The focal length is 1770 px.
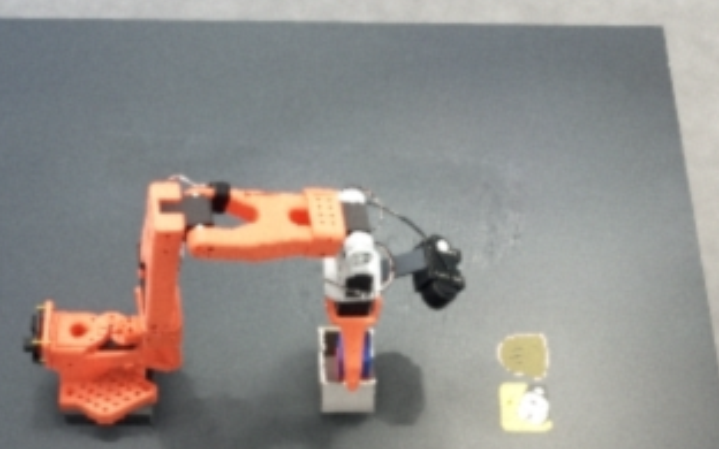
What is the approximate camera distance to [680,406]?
1.655 meters

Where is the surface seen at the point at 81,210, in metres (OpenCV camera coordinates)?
(-0.277, -0.014, 1.759)

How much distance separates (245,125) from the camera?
1.832m

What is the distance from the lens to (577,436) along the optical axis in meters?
1.631

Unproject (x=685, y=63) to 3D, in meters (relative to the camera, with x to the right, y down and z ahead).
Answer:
(0.531, -0.263, 2.892)

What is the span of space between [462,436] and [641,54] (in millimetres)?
520

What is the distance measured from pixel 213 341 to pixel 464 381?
0.240m

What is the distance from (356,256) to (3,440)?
384 mm

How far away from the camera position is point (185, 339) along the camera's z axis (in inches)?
65.94

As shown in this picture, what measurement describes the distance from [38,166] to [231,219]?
20.8 cm

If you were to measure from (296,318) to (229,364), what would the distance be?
8.2cm

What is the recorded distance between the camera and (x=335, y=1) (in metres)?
2.941

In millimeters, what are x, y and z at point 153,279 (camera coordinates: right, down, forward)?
(-172, 46, 1470)

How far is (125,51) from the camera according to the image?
1885 millimetres

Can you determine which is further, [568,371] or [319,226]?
[568,371]

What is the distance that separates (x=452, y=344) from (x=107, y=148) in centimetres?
41.5

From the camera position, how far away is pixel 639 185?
1808 mm

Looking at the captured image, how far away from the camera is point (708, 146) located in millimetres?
2791

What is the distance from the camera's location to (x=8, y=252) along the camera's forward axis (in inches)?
67.93
